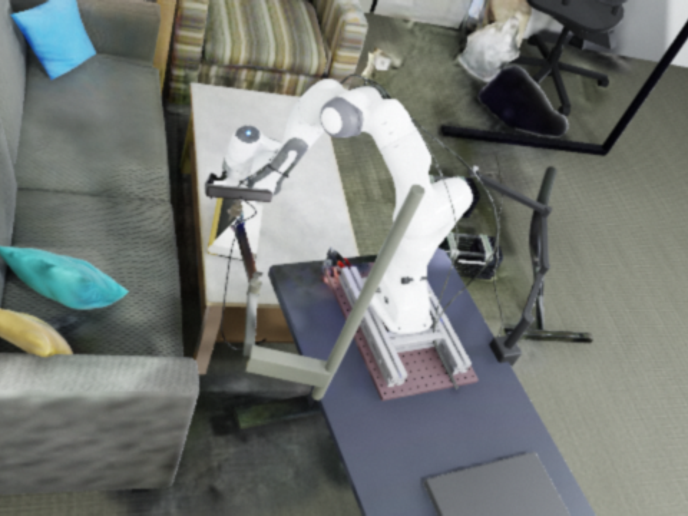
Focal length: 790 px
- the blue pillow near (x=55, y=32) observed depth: 2.93 m
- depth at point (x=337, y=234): 2.86 m
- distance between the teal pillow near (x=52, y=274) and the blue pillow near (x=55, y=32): 1.23 m
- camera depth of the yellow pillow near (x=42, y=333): 1.97 m
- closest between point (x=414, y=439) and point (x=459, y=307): point (x=414, y=439)
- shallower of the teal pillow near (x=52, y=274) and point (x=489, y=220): the teal pillow near (x=52, y=274)
